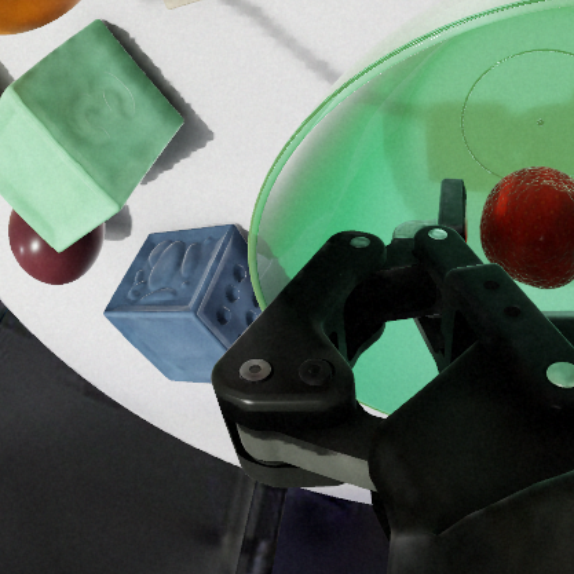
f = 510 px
**Report the depth value at the green block at (75, 146). [cm] No need to be exact. Just the number.**
16

**Which object, the point at (280, 76) or the point at (66, 281), has more distance to the camera?**
point at (66, 281)

**Measure how far the point at (77, 362) and the green block at (75, 146) are from each other. [cm] No need to be exact. Just the number.**
34

**How much is the distance from the point at (208, 293) to the point at (66, 281)? [cm] No need to be exact. Just the number.**
8

**Which is closer: the point at (496, 409), the point at (208, 293)?**
point at (496, 409)

